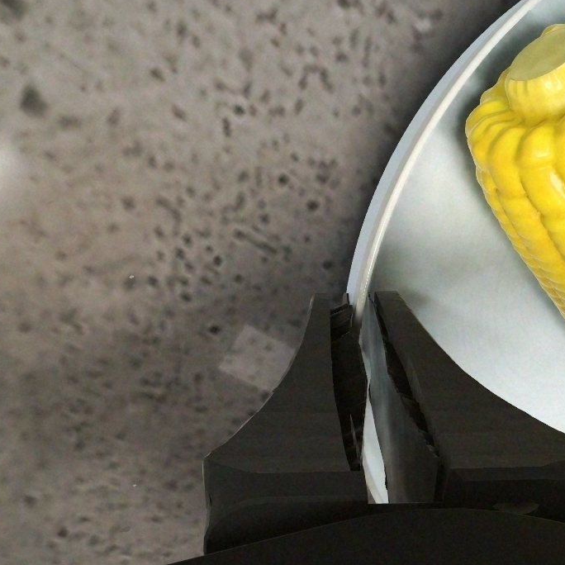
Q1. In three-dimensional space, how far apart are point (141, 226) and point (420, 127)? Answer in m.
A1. Point (141, 226) and point (420, 127) are 0.057 m apart.

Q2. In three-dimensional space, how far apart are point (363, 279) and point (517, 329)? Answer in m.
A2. Point (363, 279) and point (517, 329) are 0.067 m apart.

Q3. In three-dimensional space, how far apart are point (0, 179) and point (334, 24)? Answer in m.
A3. Point (0, 179) and point (334, 24) are 0.071 m apart.

